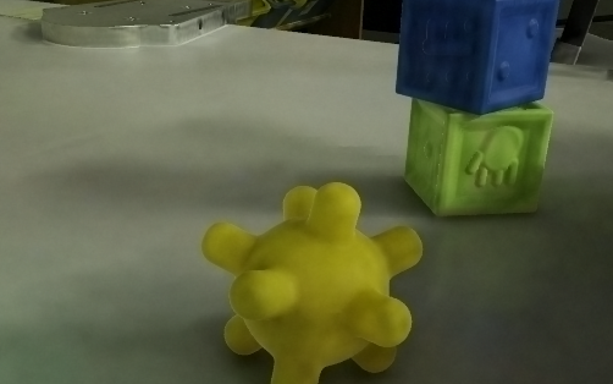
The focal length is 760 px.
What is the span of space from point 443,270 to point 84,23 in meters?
0.564

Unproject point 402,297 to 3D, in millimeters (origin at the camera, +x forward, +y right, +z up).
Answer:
(309, 39, -43)

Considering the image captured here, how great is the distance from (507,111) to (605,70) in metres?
0.400

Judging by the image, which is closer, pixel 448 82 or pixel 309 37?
pixel 448 82

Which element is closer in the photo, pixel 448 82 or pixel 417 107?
pixel 448 82

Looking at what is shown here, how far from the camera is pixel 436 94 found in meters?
0.380

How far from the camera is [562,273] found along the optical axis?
336 mm

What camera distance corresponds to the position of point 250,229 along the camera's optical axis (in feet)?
1.200

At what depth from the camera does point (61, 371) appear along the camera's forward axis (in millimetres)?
251

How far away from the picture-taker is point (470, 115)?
37.0cm

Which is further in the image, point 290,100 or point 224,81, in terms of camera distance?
point 224,81

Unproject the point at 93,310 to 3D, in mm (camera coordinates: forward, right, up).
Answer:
(289, -84, -46)

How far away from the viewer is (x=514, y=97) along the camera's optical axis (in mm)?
379

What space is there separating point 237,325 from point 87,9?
695 millimetres

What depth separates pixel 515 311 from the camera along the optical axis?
30.3cm

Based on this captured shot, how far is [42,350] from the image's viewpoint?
262 mm

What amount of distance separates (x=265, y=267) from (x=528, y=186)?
0.205 metres
